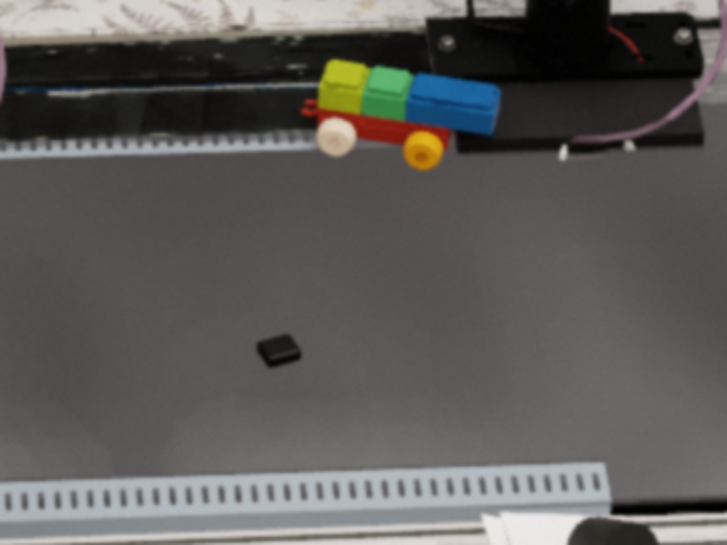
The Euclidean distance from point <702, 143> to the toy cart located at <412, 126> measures 0.2 m.
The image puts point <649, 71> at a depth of 4.0 m.
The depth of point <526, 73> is 4.0 m.
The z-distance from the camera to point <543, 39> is 4.0 m.
